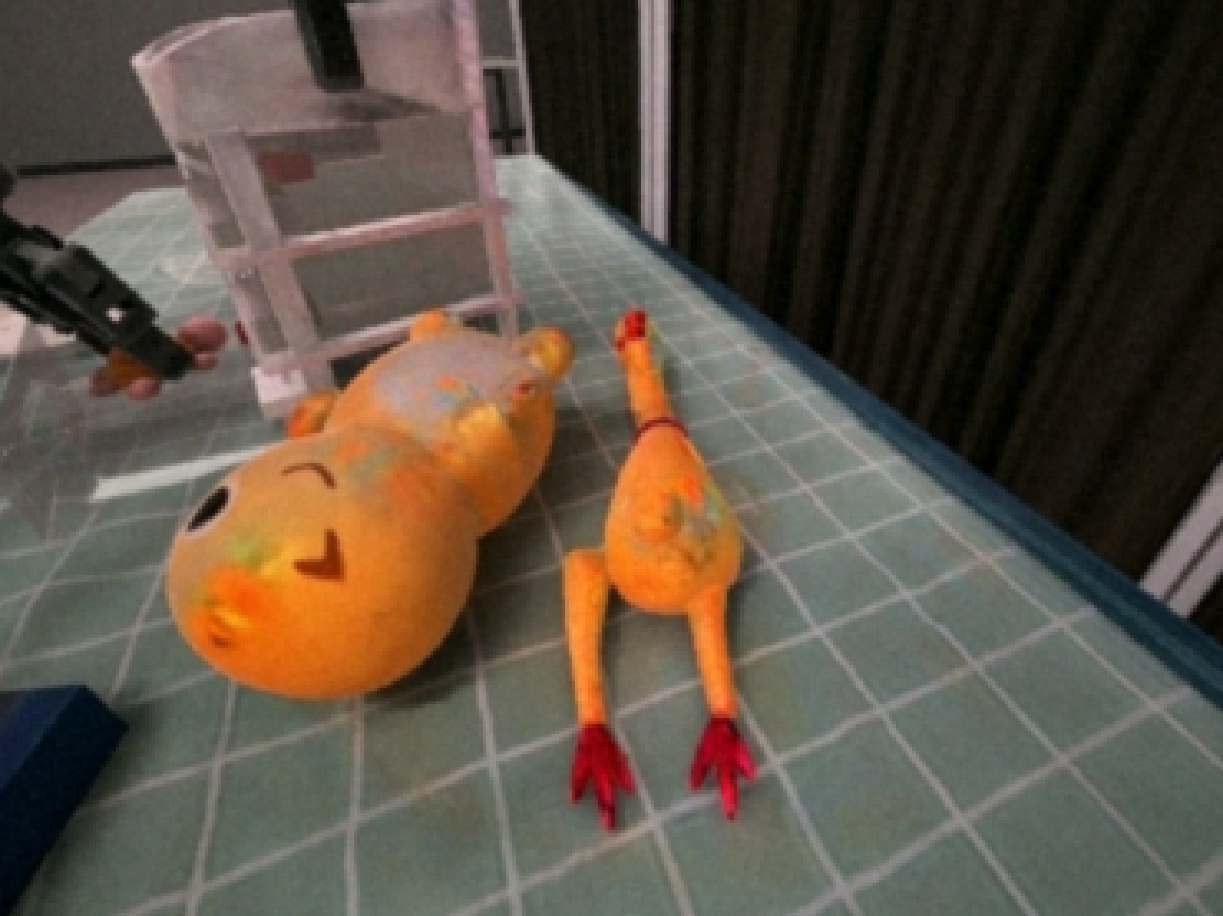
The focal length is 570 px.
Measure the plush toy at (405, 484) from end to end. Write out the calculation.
Real size ≈ 19.7 cm
Edge pixels: (225, 672), (558, 327)
Size in pixels = sqrt((558 - 225)^2 + (672 - 327)^2) = 479 px
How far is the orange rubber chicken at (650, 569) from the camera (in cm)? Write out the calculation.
Real size ≈ 7.6 cm
Edge pixels: (565, 572), (739, 566)
Size in pixels = sqrt((739 - 565)^2 + (572 - 566)^2) = 174 px
Depth = focal length * real size / size in pixels = 570 * 7.6 / 174 = 24.9 cm
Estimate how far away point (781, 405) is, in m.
0.393
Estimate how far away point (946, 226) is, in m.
0.650
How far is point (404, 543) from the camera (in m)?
0.194
